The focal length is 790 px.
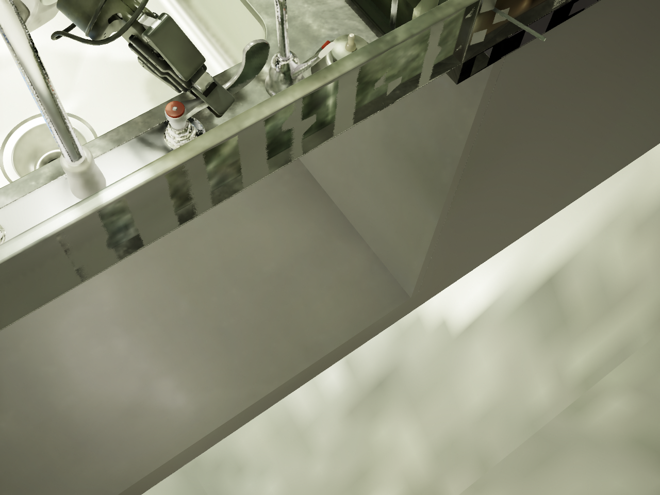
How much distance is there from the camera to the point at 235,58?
101.3 cm

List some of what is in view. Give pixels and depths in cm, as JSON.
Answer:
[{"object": "faucet spout", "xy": [19, 35], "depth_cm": 55.5}, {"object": "faucet handle", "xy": [257, 48], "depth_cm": 73.1}]

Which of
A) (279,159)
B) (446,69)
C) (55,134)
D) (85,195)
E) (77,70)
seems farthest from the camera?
(77,70)

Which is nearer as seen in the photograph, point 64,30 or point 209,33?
point 64,30

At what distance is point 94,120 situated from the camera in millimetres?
991

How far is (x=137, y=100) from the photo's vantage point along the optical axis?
1.003 m

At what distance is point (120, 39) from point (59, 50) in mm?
80

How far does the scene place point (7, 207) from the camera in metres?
0.739

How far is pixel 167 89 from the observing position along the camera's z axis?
101.0cm

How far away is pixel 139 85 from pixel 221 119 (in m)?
0.245

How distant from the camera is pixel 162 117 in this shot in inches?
32.20

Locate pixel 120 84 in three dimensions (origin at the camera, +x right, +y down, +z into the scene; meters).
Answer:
(-0.268, -0.208, 1.013)

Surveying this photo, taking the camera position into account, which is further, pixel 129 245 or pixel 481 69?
pixel 481 69

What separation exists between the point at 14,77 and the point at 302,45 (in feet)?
1.316

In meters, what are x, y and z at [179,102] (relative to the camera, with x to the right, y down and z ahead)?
(-0.141, -0.136, 0.745)

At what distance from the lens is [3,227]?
0.730m

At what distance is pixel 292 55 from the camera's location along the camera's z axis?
2.619ft

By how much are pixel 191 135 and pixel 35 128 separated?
319 millimetres
